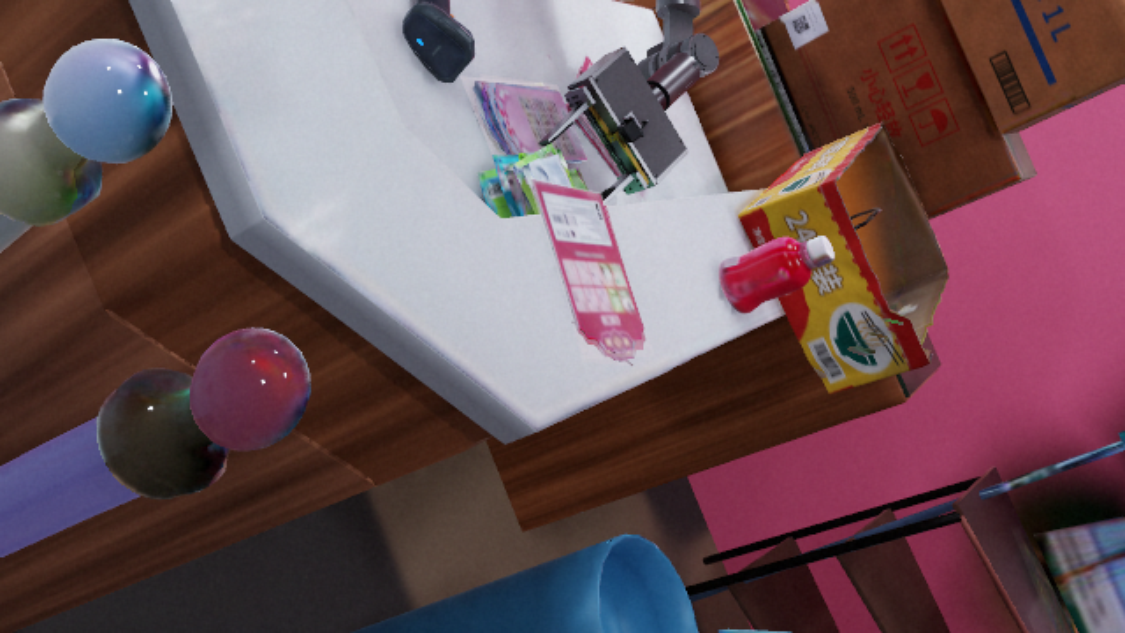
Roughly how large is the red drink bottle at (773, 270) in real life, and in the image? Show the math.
Real size ≈ 11.7 cm
Endpoints: (722, 291), (809, 256)
Size in pixels = sqrt((809 - 722)^2 + (291 - 256)^2) = 94 px
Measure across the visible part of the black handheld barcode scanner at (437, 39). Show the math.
Real size ≈ 6.7 cm
Endpoints: (414, 55), (460, 24)
Size in pixels = sqrt((460 - 414)^2 + (55 - 24)^2) = 55 px
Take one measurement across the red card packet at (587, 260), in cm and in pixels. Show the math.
Real size ≈ 19.4 cm
Endpoints: (563, 184), (619, 356)
Size in pixels = sqrt((619 - 563)^2 + (356 - 184)^2) = 181 px
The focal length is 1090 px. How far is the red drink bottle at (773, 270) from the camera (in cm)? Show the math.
Depth = focal length * real size / size in pixels = 1090 * 11.7 / 94 = 135.7 cm
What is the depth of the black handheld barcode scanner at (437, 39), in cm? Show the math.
Depth = focal length * real size / size in pixels = 1090 * 6.7 / 55 = 132.8 cm
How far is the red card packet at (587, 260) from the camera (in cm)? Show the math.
Depth = focal length * real size / size in pixels = 1090 * 19.4 / 181 = 116.8 cm
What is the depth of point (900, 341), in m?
1.53
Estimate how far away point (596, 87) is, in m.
1.37
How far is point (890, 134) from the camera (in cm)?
191.1
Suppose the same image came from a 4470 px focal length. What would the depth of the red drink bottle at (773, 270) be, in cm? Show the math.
Depth = focal length * real size / size in pixels = 4470 * 11.7 / 94 = 556.4 cm
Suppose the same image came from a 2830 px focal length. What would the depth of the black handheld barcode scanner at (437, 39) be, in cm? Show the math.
Depth = focal length * real size / size in pixels = 2830 * 6.7 / 55 = 344.7 cm
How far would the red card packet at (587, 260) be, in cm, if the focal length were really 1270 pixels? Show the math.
Depth = focal length * real size / size in pixels = 1270 * 19.4 / 181 = 136.1 cm
